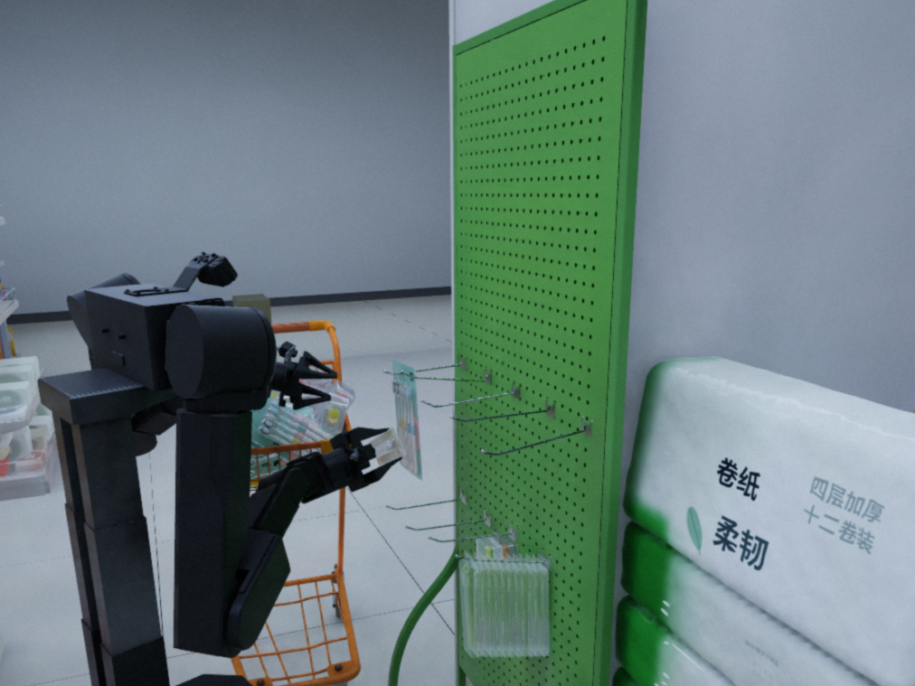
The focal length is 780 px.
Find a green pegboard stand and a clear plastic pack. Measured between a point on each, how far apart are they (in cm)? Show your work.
Green pegboard stand: pixel (495, 49), depth: about 133.4 cm
Clear plastic pack: pixel (469, 596), depth: about 130.6 cm
Gap across the image: about 92.8 cm
Depth gap = 133.4 - 130.6 = 2.8 cm
Total distance = sqrt(gap across the image^2 + depth gap^2) = sqrt(92.8^2 + 2.8^2) = 92.8 cm
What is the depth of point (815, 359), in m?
1.307
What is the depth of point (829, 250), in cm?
125.8
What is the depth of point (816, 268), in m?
1.259
